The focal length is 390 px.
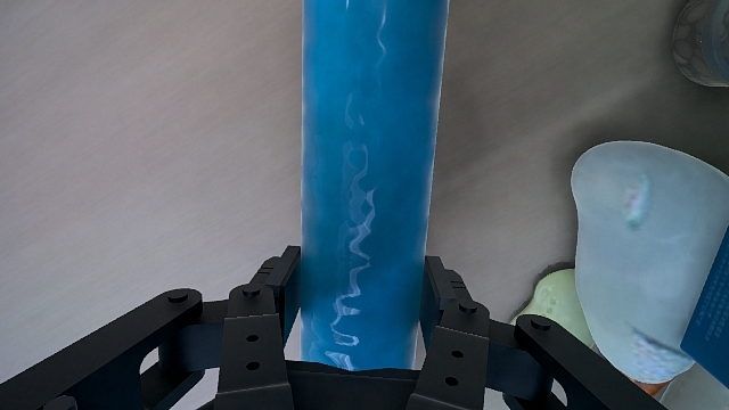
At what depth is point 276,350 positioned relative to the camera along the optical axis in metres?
0.079

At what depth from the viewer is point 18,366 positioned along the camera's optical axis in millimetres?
256

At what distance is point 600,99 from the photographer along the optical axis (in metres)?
0.204

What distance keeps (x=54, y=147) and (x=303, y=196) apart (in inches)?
7.02

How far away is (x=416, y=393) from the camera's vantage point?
7.0 centimetres

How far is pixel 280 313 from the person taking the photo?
12.1 centimetres

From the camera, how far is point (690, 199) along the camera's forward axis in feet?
0.533

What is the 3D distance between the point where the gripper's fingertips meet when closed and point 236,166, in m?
0.108

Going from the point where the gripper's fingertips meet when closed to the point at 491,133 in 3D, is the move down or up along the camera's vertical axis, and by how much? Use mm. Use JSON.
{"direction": "up", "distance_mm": 67}

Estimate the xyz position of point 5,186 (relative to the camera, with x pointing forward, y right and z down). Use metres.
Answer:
(0.225, -0.205, -0.011)

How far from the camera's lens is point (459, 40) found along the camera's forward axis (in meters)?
0.199

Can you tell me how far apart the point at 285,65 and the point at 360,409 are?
0.176 m

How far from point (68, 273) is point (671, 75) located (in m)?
0.355

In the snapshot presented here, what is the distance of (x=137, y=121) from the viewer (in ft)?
0.699

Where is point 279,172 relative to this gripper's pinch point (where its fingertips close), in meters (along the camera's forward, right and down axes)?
(0.066, -0.046, -0.047)

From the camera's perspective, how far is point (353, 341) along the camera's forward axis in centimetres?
12.9

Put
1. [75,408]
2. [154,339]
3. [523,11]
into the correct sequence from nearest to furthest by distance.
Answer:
[75,408]
[154,339]
[523,11]

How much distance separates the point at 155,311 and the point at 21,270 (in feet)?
0.687

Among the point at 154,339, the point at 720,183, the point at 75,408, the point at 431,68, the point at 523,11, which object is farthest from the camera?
the point at 523,11

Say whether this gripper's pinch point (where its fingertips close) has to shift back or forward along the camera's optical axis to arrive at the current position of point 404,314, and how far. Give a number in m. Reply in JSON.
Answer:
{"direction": "back", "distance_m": 0.020}

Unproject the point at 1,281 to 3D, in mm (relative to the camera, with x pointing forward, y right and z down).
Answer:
(241, -222, 47)

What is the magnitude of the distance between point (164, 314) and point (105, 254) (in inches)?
6.77

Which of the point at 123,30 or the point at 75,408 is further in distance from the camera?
the point at 123,30

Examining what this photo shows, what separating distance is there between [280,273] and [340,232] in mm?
25

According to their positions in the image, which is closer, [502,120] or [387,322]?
[387,322]

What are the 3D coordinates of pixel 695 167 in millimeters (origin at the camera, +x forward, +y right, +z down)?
(168, 142, -16)
